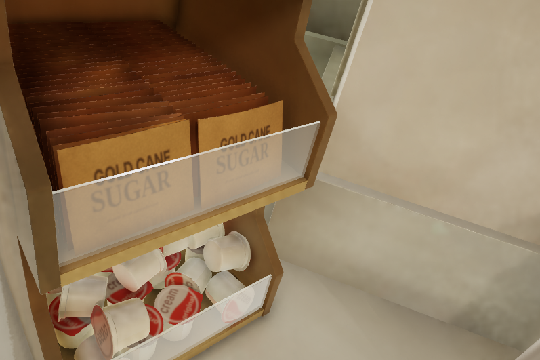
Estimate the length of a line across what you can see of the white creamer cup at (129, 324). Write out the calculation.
Real size ≈ 3.6 cm
Edges: (94, 334), (149, 320)
Apparent size = sqrt((149 - 94)^2 + (334 - 320)^2) = 57 px
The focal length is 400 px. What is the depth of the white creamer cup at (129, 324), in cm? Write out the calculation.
Depth = focal length * real size / apparent size = 400 * 3.6 / 57 = 25.3 cm
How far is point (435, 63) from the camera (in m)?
0.274
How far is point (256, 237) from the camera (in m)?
0.311
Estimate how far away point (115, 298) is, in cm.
28.0
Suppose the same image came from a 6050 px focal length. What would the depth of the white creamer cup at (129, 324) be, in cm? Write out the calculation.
Depth = focal length * real size / apparent size = 6050 * 3.6 / 57 = 382.1 cm
